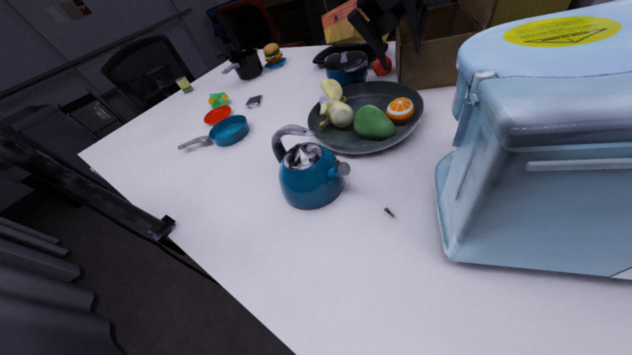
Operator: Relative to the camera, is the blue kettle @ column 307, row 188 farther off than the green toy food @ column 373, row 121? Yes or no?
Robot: no
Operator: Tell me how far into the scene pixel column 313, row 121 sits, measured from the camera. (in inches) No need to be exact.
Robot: 20 inches
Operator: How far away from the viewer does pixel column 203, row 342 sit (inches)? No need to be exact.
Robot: 38 inches
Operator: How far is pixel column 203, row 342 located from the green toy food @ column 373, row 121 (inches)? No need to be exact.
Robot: 47 inches
